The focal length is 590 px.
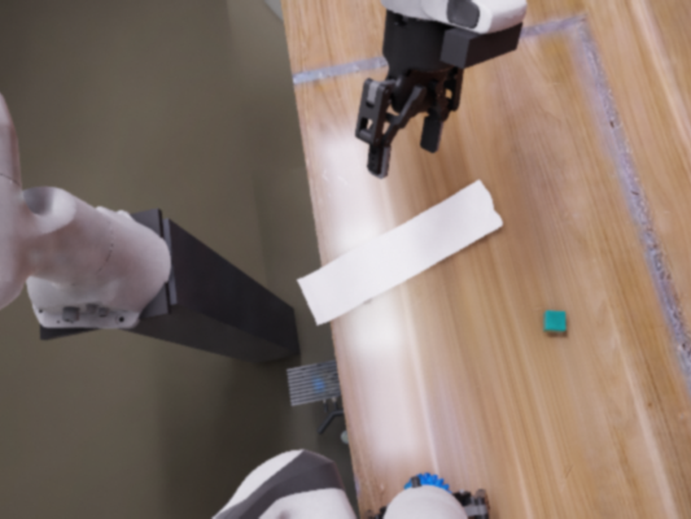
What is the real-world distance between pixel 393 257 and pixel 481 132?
0.239 meters

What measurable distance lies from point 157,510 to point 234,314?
33.44 inches

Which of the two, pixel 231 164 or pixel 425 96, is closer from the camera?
pixel 425 96

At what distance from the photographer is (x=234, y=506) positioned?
1.446ft

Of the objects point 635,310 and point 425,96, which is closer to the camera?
point 425,96

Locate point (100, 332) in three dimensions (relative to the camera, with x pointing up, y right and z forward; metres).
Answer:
(-0.227, -0.758, 1.841)

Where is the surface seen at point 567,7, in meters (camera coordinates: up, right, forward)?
(0.405, 0.356, 0.928)

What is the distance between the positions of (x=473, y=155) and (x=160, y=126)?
1405 mm

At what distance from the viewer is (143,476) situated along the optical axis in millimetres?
1712

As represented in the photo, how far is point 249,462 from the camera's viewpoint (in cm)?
167.8

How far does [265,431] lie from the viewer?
169.3 cm

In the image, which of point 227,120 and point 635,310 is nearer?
point 635,310

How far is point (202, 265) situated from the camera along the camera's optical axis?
3.453 feet

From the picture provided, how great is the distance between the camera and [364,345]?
842 millimetres

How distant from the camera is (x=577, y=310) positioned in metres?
0.810

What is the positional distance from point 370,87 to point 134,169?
160.3 centimetres

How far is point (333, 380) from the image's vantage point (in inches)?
52.90
